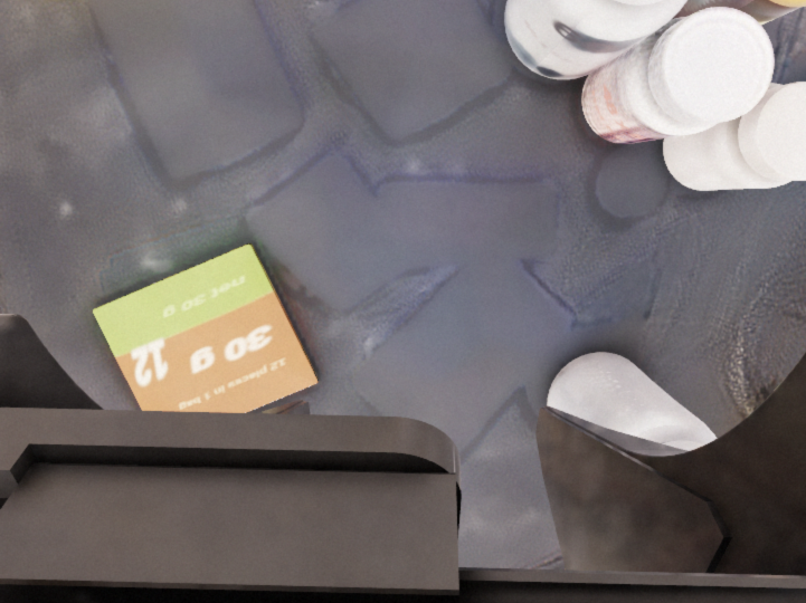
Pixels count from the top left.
Would you say the green brown medicine carton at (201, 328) is less than 6 cm from the gripper's fingertips? Yes or no? Answer: No
Would you say the point at (695, 2) is less than 15 cm from the gripper's fingertips? Yes or no? Answer: No
Would you say the point at (604, 84) is less than 20 cm from the gripper's fingertips? Yes or no? Answer: Yes
